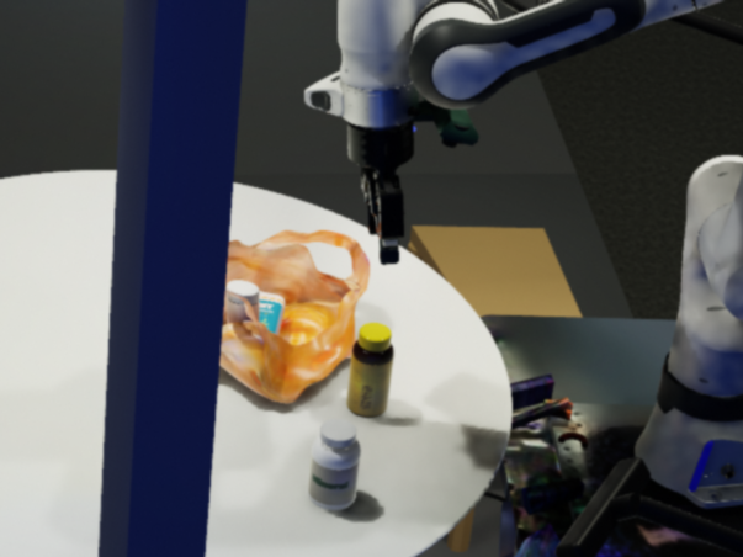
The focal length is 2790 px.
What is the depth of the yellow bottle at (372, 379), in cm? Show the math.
Actual size ≈ 5.0 cm
Endpoints: (348, 376), (390, 382)
Apparent size = √((390 - 348)² + (382 - 376)²) = 42 px
Depth = focal length × actual size / apparent size = 2790 × 5.0 / 42 = 332.1 cm
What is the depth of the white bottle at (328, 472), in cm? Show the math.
Actual size ≈ 5.6 cm
Endpoints: (309, 471), (358, 476)
Apparent size = √((358 - 309)² + (476 - 471)²) = 49 px
Depth = focal length × actual size / apparent size = 2790 × 5.6 / 49 = 318.9 cm
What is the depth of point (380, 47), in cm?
306.9
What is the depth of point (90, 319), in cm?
346.5
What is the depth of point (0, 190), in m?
3.69
